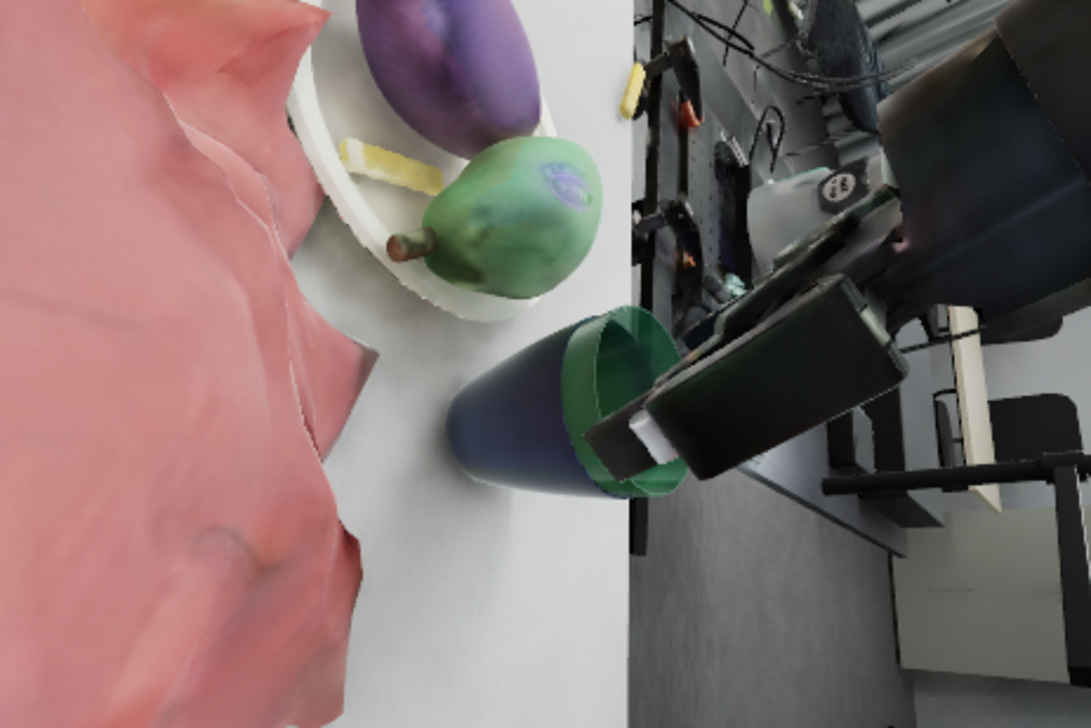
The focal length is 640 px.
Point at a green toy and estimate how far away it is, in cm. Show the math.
Location: (512, 227)
Opposite edges: (450, 283), (588, 152)
Size in the image = √((588 - 450)² + (283 - 152)²) = 190 px
True size ≈ 8.4 cm
Distance = focal length · true size / size in the image = 640 · 8.4 / 190 = 28.3 cm
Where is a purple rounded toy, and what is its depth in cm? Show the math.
Location: (434, 55)
Opposite edges: (372, 74), (520, 17)
Size in the image = √((520 - 372)² + (74 - 17)²) = 159 px
True size ≈ 6.8 cm
Distance = focal length · true size / size in the image = 640 · 6.8 / 159 = 27.4 cm
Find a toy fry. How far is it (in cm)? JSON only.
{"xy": [366, 156], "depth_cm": 27.4}
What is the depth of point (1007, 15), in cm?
14.6
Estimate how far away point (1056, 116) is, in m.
0.132
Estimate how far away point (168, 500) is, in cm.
13.6
